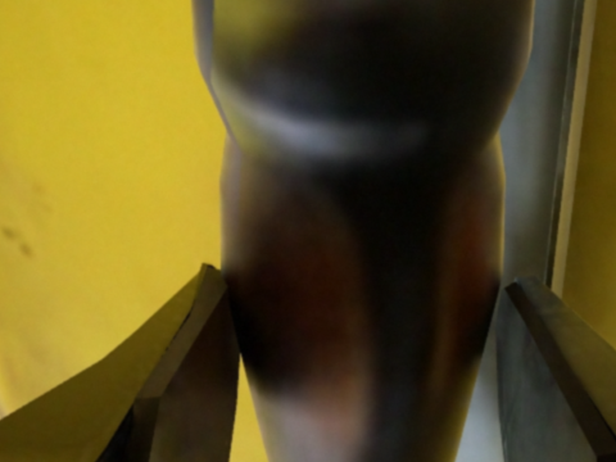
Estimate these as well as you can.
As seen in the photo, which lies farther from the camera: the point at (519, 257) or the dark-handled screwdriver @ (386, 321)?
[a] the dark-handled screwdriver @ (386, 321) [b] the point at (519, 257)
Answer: [b] the point at (519, 257)
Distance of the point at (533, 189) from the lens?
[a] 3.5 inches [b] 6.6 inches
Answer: [b] 6.6 inches
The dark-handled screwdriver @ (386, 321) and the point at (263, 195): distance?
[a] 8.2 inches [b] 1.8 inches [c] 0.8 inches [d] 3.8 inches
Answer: [c] 0.8 inches
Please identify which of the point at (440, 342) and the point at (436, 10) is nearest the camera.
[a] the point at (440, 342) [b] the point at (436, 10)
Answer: [b] the point at (436, 10)
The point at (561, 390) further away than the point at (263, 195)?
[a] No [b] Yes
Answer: [a] No
